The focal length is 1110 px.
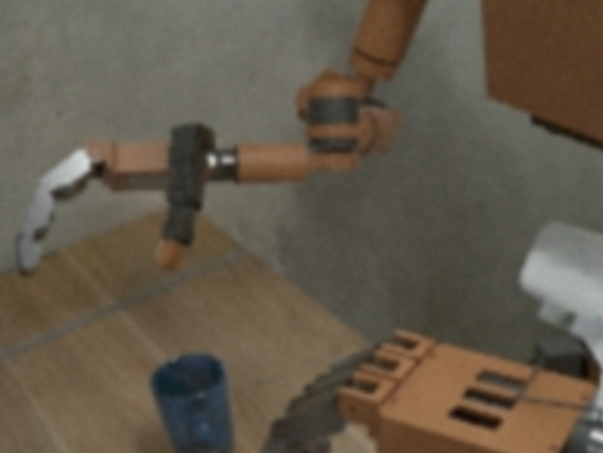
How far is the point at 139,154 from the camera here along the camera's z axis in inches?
52.47

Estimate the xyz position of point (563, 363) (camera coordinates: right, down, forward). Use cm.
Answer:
(19.5, 10.4, 85.2)

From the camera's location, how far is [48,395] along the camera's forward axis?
4.523 ft

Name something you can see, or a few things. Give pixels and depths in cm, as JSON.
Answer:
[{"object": "dark blue cup", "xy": [195, 420], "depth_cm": 114.5}]

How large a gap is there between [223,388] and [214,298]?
1.171ft

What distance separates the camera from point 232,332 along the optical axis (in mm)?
1447

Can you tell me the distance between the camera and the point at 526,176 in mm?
2190

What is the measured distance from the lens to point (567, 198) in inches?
89.31

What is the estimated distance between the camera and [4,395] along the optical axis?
1392mm

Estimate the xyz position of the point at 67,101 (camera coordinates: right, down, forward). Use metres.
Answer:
(-0.349, -0.186, 1.650)

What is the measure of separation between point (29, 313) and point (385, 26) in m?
0.654

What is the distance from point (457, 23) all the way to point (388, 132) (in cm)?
47.1

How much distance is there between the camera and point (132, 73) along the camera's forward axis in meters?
1.690

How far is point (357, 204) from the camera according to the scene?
6.572ft
